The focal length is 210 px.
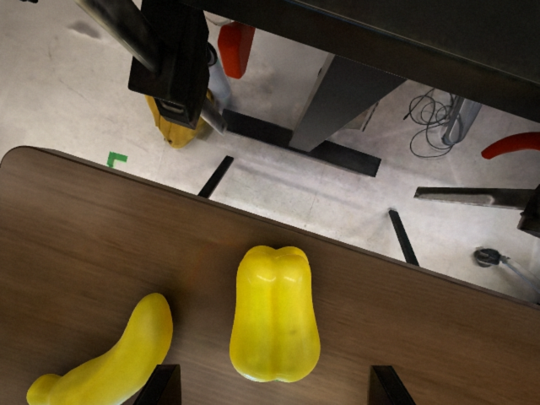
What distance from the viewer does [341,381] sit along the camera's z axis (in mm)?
142

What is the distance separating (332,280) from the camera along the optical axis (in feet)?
0.44

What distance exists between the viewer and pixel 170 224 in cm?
13.0

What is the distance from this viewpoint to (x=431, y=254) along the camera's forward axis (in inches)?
33.40

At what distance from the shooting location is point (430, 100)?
2.569ft

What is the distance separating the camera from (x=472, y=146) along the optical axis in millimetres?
800

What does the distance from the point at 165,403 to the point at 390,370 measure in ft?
0.24

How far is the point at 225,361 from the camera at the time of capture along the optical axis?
14.1 cm

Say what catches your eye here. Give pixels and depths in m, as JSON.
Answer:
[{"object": "yellow bell pepper", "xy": [272, 278], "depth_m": 0.097}]

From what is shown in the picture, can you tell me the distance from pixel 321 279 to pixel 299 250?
3.2 cm

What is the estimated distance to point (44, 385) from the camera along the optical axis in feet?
0.41

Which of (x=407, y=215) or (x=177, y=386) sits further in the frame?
(x=407, y=215)

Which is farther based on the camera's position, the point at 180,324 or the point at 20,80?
the point at 20,80

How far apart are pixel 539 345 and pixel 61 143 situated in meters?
1.23

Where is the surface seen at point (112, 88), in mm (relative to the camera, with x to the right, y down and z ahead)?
(-586, -426, 790)

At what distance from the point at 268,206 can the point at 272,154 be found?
0.20 meters

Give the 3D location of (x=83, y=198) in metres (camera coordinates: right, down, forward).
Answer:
(-0.113, -0.002, 0.129)
